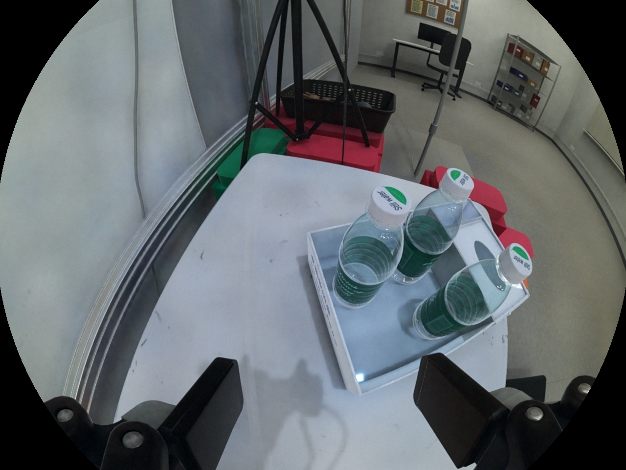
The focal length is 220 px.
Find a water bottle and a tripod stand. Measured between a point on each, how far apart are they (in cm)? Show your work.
Water bottle: at (354, 276), depth ≈ 20.3 cm
Tripod stand: at (300, 127), depth ≈ 58.3 cm
Gap in the image plane ≈ 36.1 cm
Depth gap = 58.3 − 20.3 = 38.0 cm
Straight-line distance = √(gap in the image plane² + depth gap²) = √(36.1² + 38.0²) = 52.4 cm
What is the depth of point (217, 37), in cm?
42.6
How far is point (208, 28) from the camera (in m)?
0.373
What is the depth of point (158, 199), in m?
0.446
